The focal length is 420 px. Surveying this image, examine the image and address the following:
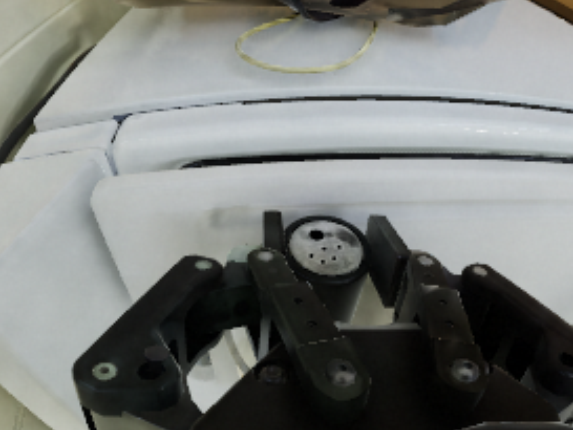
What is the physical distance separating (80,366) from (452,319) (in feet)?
0.28

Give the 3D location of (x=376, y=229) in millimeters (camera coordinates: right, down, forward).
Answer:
(35, 5, 160)

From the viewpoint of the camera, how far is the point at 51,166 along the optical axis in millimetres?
184

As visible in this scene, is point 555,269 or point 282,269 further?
point 555,269

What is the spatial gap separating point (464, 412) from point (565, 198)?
0.553ft

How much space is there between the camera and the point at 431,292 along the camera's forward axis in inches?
4.16

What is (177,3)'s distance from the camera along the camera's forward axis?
1.056 ft

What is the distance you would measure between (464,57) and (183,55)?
0.20 meters

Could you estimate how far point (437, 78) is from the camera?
239 mm

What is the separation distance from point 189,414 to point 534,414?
0.07 m

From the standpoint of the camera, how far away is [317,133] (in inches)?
8.25

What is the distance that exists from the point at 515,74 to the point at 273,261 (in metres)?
0.24

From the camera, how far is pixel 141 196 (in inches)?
6.83

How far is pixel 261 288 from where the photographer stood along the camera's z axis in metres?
0.11

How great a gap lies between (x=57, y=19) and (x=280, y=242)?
342 millimetres

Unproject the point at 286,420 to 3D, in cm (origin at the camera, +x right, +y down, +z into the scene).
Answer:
(0.1, 3.8, 7.2)

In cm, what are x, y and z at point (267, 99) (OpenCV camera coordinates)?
(-1.0, -6.4, 22.6)

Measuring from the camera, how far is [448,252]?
0.21 m

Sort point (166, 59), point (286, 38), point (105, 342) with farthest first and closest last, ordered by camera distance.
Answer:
1. point (286, 38)
2. point (166, 59)
3. point (105, 342)

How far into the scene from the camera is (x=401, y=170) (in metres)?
0.18

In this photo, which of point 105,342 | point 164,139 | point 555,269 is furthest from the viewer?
point 555,269

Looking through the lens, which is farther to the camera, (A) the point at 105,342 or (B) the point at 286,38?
(B) the point at 286,38
